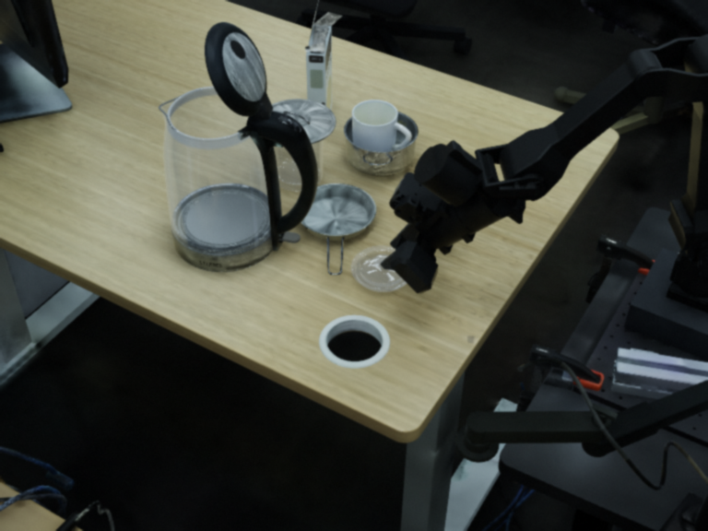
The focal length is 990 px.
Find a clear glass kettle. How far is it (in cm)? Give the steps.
Pixel: (233, 218)
Opposite edges: (163, 154), (308, 136)
Size in pixels = sqrt((308 - 163)^2 + (154 - 136)^2) = 146 px
Real size ≈ 19.9 cm
Depth = focal length * real size / size in pixels = 990 * 19.9 / 146 = 134.9 cm
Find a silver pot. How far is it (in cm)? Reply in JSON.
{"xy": [384, 163], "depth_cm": 154.4}
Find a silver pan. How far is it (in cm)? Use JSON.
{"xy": [336, 209], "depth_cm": 153.0}
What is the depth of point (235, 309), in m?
1.375
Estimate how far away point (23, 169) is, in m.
1.600
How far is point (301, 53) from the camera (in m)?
1.859
